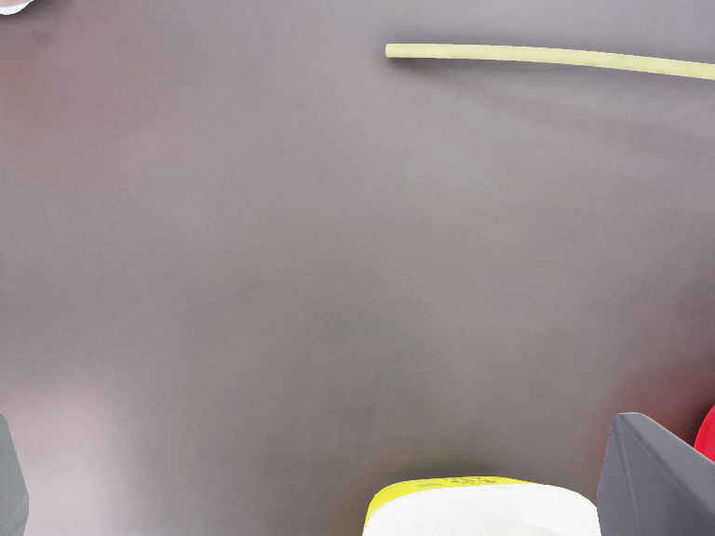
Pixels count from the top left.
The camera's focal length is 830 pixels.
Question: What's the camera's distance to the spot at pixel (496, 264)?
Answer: 11.8 in.

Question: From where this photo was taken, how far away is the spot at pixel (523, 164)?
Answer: 12.1 in.

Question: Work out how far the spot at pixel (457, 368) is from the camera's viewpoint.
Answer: 11.4 in.

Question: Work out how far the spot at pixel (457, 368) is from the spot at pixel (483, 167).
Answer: 3.0 in.

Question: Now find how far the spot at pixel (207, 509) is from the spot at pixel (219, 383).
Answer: 1.7 in.

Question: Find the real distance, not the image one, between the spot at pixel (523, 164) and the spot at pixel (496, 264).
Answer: 1.6 in.

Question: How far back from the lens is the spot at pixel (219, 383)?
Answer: 11.5 in.

